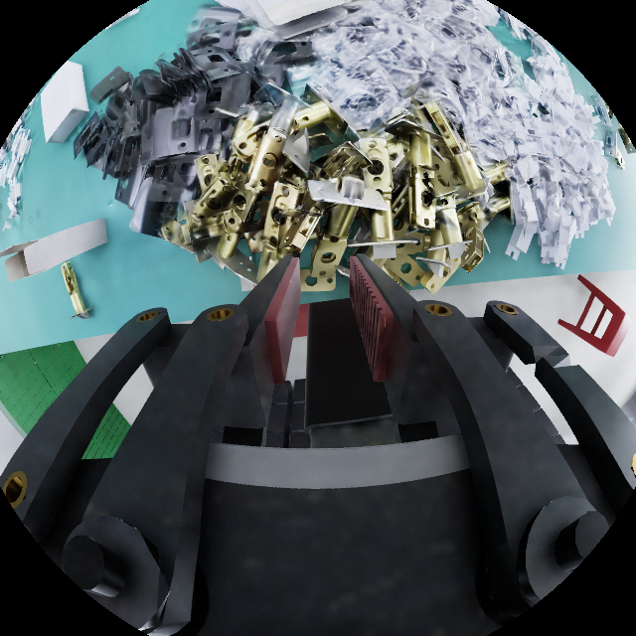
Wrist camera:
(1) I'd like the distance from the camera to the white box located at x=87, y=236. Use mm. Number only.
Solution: 195
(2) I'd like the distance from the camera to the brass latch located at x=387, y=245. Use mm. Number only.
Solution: 185
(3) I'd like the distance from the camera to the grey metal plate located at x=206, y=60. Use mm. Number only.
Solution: 126
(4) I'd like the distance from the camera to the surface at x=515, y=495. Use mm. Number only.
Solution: 12
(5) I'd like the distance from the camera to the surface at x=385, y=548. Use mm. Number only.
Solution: 14
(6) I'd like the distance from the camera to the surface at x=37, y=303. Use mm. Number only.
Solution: 270
